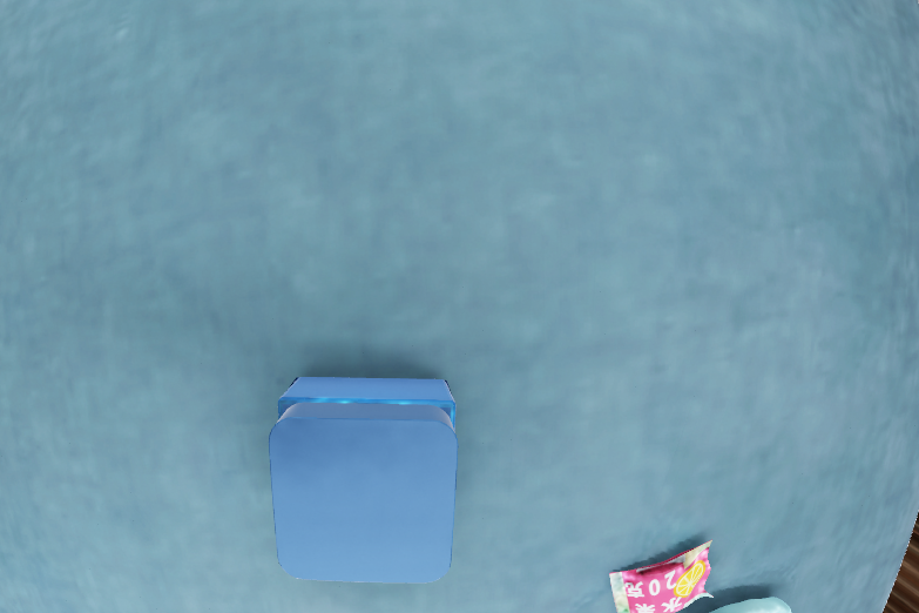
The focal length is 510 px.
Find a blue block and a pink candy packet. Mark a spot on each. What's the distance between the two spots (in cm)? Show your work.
Blue block: pixel (377, 506), depth ~ 16.2 cm
Pink candy packet: pixel (659, 600), depth ~ 22.3 cm
Offset across the image ~ 15.9 cm
Depth offset = 22.3 - 16.2 = 6.1 cm
Total distance = sqrt(offset across the image**2 + depth offset**2) = sqrt(15.9**2 + 6.1**2) = 17.0 cm
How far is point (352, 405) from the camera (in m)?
0.171
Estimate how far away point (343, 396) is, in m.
0.178
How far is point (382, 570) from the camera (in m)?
0.166
